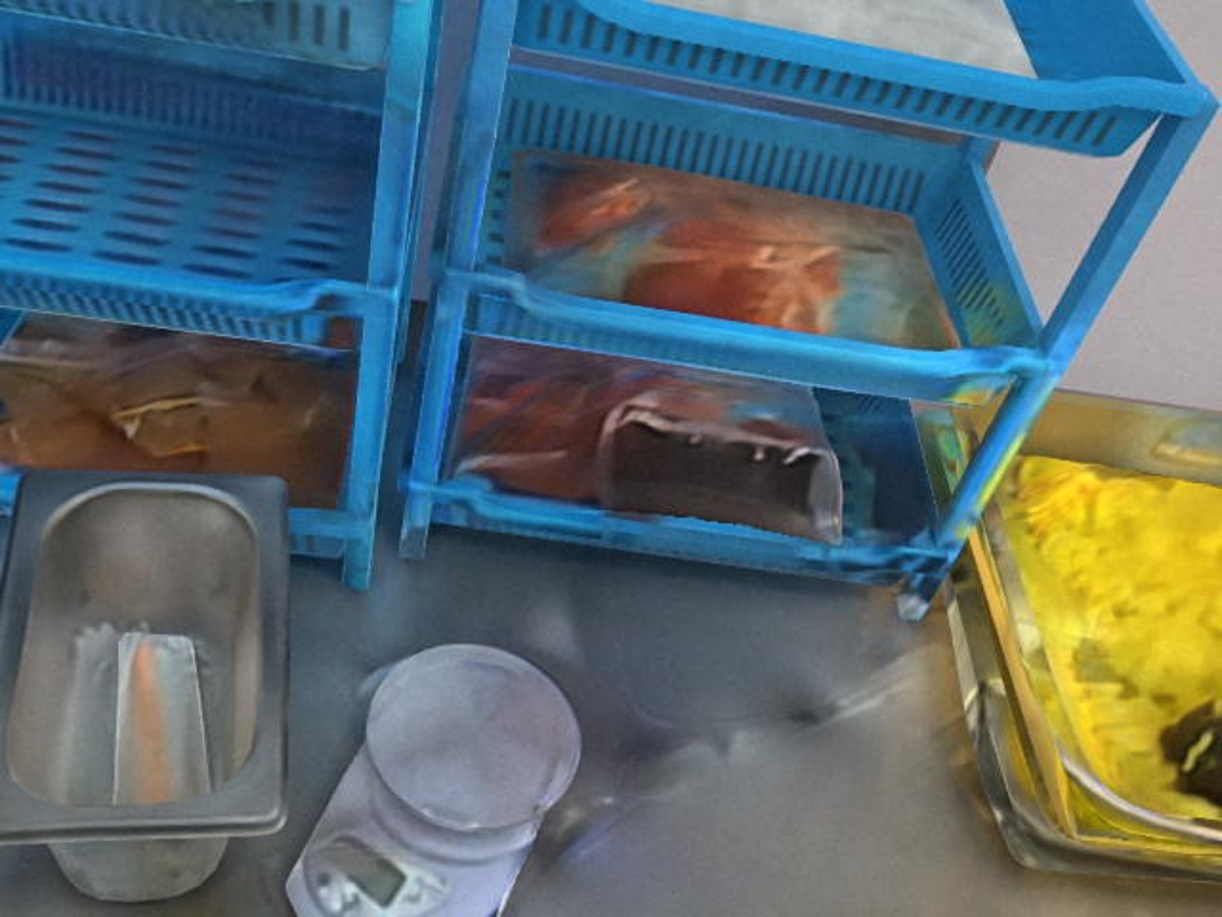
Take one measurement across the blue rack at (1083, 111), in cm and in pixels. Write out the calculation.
Physical size ≈ 29.7 cm
Edge pixels: (431, 238), (1095, 318)
Apparent size = √((1095 − 431)² + (318 − 238)²) = 669 px
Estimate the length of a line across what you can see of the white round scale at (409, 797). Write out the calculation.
Physical size ≈ 8.7 cm
Edge pixels: (353, 758), (532, 843)
Apparent size = √((532 − 353)² + (843 − 758)²) = 198 px
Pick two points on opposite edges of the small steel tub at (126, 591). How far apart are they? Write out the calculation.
Physical size ≈ 17.5 cm
Edge pixels: (145, 472), (145, 899)
Apparent size = 899 − 472 = 427 px
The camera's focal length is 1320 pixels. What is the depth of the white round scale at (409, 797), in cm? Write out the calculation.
Depth = focal length × physical size ÷ apparent size = 1320 × 8.7 ÷ 198 = 58.0 cm
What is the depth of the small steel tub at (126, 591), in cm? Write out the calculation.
Depth = focal length × physical size ÷ apparent size = 1320 × 17.5 ÷ 427 = 54.1 cm
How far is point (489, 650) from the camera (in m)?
0.622
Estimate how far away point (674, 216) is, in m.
0.693
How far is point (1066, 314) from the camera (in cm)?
59.7
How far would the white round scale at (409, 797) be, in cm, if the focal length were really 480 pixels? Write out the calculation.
Depth = focal length × physical size ÷ apparent size = 480 × 8.7 ÷ 198 = 21.1 cm
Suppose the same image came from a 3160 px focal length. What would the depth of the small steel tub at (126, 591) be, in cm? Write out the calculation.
Depth = focal length × physical size ÷ apparent size = 3160 × 17.5 ÷ 427 = 129.5 cm
